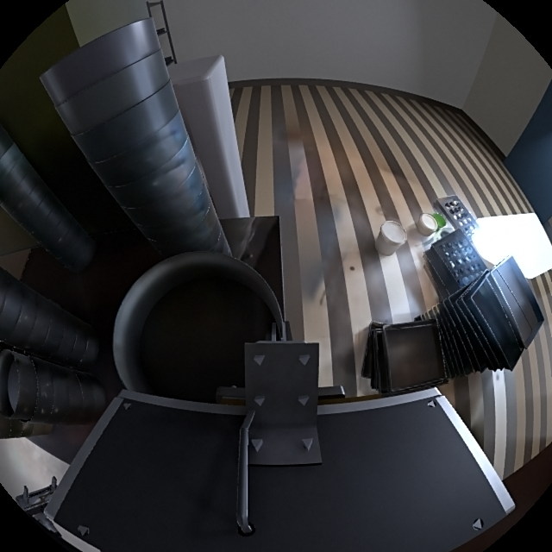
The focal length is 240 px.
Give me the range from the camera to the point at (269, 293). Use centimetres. 20.4
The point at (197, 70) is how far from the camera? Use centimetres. 44.4
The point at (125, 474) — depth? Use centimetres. 5.0
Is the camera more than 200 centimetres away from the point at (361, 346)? No.
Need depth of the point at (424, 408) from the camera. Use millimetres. 81
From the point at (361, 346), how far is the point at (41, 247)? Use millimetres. 1781
